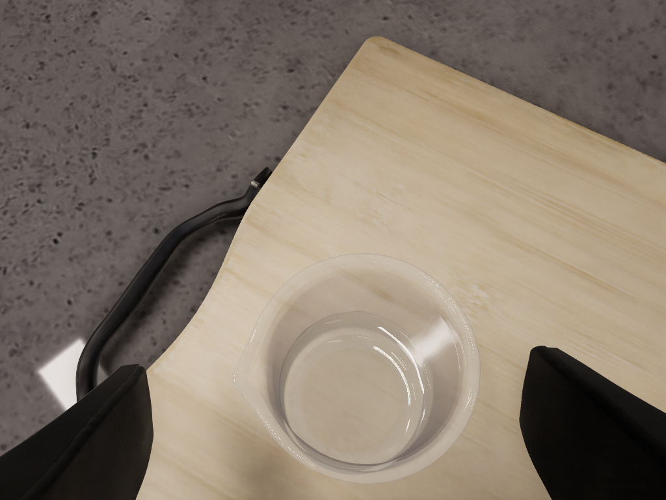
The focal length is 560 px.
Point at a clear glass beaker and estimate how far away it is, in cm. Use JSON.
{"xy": [378, 375], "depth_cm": 15.5}
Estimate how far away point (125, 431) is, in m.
0.11
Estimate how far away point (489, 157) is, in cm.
20.8
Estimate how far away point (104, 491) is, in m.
0.10
